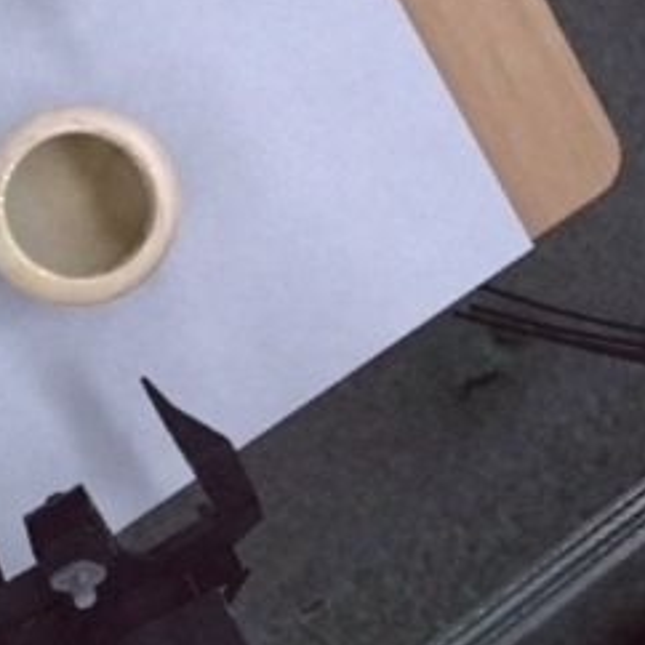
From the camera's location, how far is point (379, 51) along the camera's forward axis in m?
0.64

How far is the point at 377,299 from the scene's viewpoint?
25.98 inches

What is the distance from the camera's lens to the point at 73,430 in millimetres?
617

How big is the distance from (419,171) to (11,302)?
0.880 ft

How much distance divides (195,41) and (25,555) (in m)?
0.33

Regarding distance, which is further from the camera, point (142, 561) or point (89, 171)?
point (89, 171)

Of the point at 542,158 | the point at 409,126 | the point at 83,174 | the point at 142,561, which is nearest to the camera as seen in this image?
the point at 142,561

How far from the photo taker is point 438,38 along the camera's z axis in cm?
66.9

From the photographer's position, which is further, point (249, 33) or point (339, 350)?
point (339, 350)

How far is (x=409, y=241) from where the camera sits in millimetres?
661

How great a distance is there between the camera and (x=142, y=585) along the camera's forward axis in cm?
44.8

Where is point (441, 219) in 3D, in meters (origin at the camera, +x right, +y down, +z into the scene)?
(0.078, -0.068, 0.665)

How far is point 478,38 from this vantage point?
2.222 ft

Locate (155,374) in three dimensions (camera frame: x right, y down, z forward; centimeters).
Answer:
(-10.2, 3.1, 62.6)

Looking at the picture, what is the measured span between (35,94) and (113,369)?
0.17 meters

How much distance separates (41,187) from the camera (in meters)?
0.59

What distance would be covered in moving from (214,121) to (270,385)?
0.17 metres
